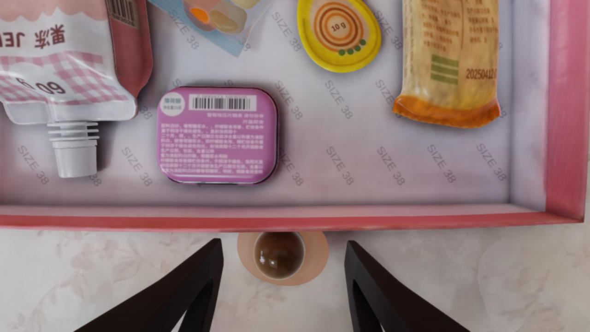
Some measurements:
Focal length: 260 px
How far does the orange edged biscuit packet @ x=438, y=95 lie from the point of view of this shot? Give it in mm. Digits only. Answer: 117
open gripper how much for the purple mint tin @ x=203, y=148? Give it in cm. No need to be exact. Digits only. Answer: 6
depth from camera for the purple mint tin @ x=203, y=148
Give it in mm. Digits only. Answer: 123
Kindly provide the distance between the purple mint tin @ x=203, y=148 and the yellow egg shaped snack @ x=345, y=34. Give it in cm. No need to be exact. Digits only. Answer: 9
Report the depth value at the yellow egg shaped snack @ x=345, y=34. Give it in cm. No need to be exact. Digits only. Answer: 12
